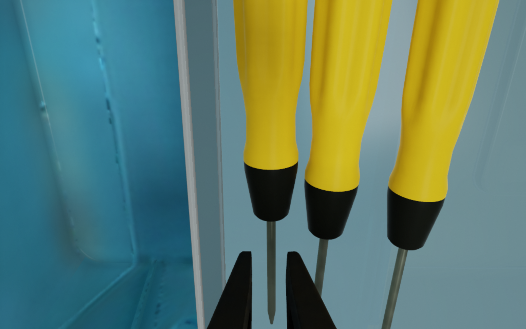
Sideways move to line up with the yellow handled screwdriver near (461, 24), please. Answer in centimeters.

right 4.3

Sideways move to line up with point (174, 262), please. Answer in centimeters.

left 5.4

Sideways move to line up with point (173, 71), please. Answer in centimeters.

left 4.4

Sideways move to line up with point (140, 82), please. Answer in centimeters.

left 6.1

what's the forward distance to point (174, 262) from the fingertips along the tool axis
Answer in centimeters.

6.6

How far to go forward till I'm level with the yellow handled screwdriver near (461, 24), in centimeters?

1.5

